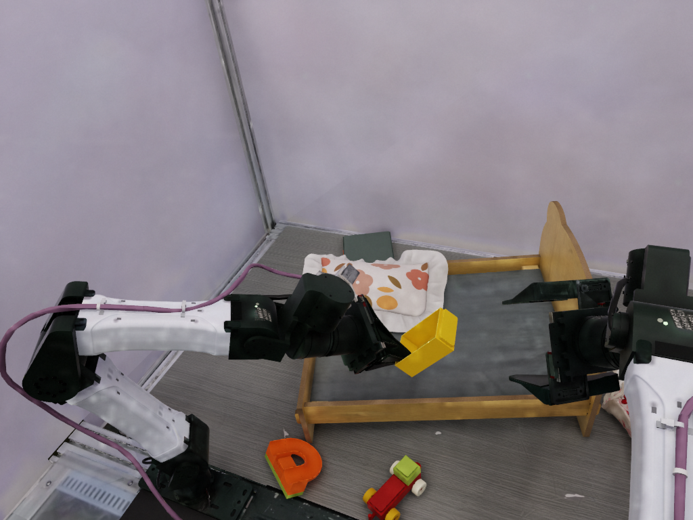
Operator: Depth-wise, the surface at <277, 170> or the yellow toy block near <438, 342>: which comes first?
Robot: the yellow toy block near <438, 342>
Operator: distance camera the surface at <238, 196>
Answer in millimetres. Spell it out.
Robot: one thousand four hundred twenty-eight millimetres
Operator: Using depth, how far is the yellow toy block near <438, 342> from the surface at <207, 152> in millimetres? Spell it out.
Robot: eight hundred three millimetres
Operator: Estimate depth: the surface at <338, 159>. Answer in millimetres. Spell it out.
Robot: one thousand three hundred forty-four millimetres
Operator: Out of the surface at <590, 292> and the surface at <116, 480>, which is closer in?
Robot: the surface at <590, 292>
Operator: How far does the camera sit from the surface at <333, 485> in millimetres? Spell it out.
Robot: eight hundred ninety-five millimetres
